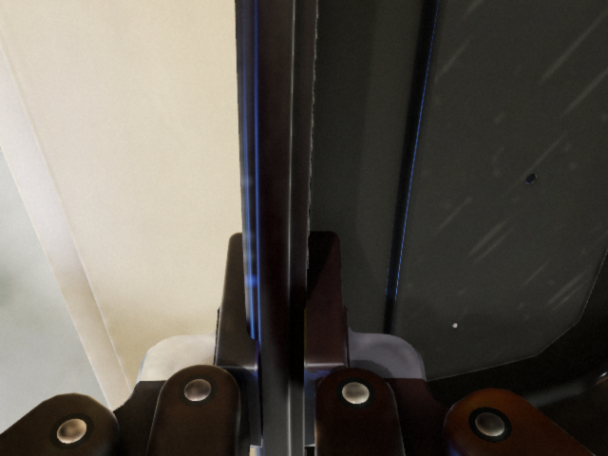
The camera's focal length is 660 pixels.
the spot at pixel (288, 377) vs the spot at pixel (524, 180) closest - the spot at pixel (288, 377)
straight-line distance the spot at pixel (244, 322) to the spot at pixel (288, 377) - 14 millimetres
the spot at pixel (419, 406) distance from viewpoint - 99 millimetres
